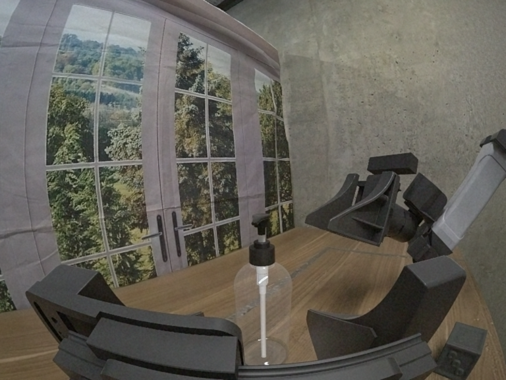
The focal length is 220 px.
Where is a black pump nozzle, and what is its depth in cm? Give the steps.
Pixel: (265, 249)
Edge pixels: (262, 213), (262, 266)
Size in the image = 266 − 213 = 53 px
Real size ≈ 5.8 cm
Distance = focal length × real size ÷ size in the image = 220 × 5.8 ÷ 53 = 24.1 cm
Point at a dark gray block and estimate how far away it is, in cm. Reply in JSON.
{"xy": [456, 332], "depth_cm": 15.0}
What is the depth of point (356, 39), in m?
0.756
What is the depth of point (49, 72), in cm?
27.0
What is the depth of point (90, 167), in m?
0.382
